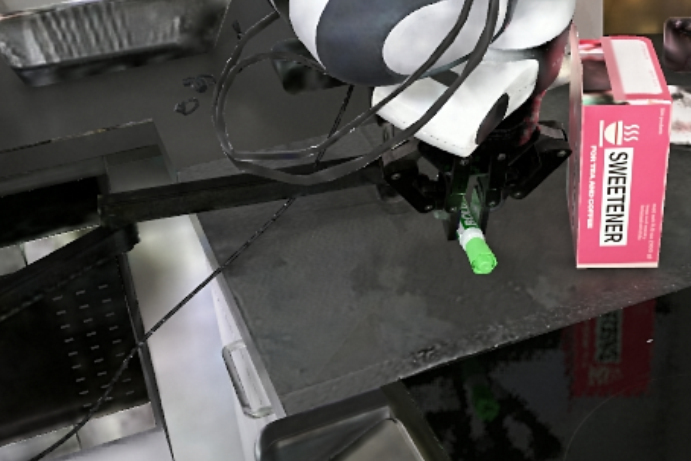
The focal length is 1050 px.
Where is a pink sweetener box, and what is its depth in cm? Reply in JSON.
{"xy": [627, 218], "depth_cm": 83.0}
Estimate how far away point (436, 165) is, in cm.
70.2
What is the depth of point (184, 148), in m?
1.06
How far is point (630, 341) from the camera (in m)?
0.77
